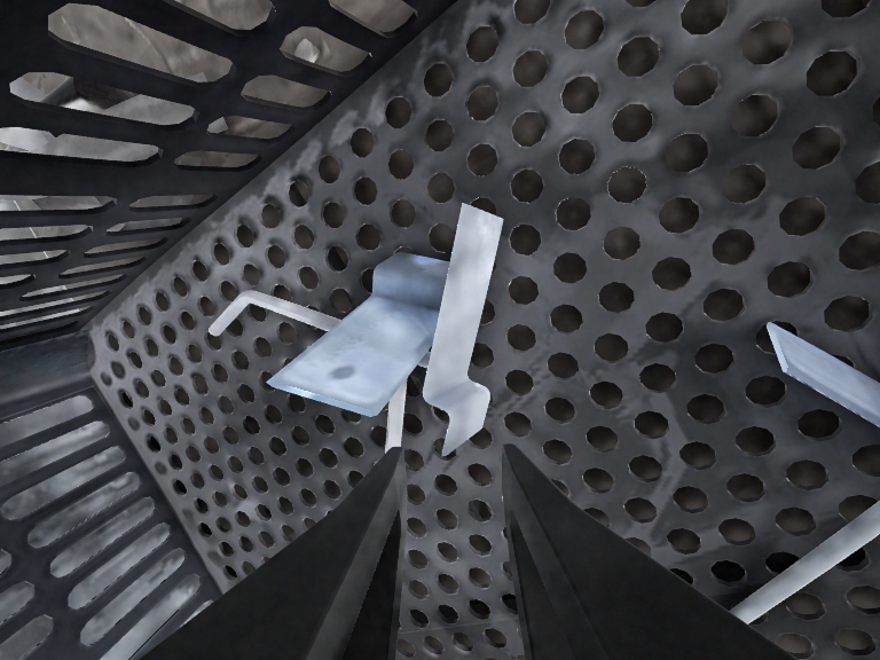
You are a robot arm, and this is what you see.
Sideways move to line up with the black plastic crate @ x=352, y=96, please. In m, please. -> Just about 0.030 metres left.
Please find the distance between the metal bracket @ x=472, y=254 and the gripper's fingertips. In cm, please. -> About 5.3 centimetres from the metal bracket @ x=472, y=254.
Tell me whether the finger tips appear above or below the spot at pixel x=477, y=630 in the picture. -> The finger tips appear above the spot at pixel x=477, y=630 in the picture.
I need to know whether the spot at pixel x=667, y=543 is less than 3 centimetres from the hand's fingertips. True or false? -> false
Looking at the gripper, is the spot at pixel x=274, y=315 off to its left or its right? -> Left.
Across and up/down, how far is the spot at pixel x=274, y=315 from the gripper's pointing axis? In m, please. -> Shift 0.066 metres left and 0.011 metres up.
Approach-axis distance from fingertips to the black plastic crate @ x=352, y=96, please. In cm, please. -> Around 6.4 centimetres forward.
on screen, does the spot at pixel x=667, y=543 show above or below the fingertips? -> In the image, the spot at pixel x=667, y=543 is below the fingertips.
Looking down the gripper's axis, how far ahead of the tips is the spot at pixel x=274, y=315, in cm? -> I'd say 6.7 centimetres.
